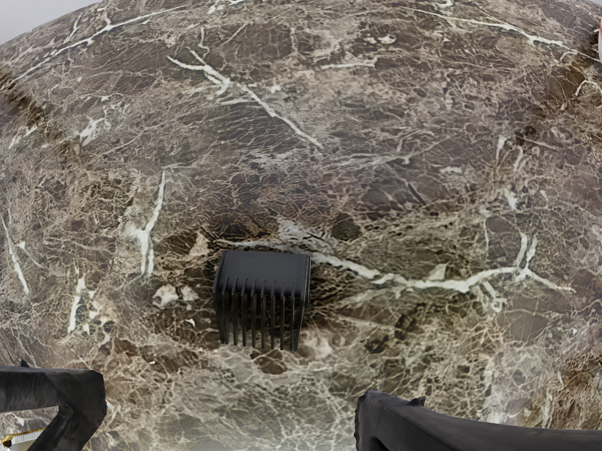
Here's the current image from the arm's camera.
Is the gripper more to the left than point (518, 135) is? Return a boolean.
True
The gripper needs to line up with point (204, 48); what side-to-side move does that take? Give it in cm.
6.0 cm left to line up with point (204, 48).
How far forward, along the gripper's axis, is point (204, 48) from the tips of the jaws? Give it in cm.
Roughly 17.4 cm ahead of the tips.
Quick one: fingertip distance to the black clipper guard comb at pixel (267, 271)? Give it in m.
It measures 0.092 m.
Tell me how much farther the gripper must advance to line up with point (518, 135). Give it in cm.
About 12.0 cm along the axis.
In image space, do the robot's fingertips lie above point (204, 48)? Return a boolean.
False.
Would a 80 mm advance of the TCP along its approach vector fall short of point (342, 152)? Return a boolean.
True
